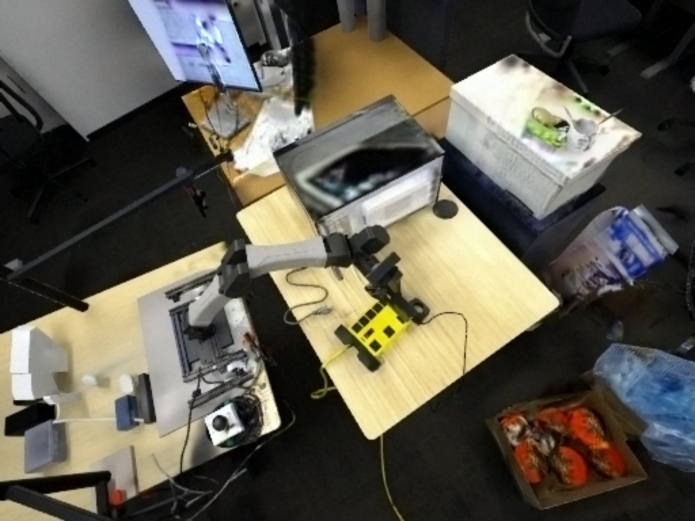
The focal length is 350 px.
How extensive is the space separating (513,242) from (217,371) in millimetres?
1148

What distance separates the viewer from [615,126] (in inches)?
42.54

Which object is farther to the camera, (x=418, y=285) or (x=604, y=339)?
(x=604, y=339)

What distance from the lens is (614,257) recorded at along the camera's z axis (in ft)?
4.556

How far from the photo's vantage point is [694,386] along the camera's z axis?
4.732 ft

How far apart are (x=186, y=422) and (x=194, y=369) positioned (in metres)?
0.147

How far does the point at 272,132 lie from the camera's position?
1.628 m

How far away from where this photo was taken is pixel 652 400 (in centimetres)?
142.3

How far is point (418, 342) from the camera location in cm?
102.3

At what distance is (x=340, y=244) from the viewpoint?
0.845 meters

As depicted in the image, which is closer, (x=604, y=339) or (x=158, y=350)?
(x=158, y=350)

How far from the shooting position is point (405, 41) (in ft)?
6.159

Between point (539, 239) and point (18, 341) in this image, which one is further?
point (539, 239)

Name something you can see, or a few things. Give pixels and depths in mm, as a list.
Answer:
- emergency stop button box (226, 417): 900 mm
- white box (542, 196): 1156 mm
- yellow power strip (383, 329): 1009 mm
- box lid (500, 90): 1214 mm
- microwave (369, 183): 978 mm
- black power adapter (407, 315): 914 mm

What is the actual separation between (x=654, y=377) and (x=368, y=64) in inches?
75.79

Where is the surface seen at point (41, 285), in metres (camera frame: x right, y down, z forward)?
(-0.928, 0.076, 1.060)

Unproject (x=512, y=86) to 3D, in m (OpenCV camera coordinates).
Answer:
(0.574, -0.607, 1.217)

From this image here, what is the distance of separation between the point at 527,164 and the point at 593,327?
45.36 inches
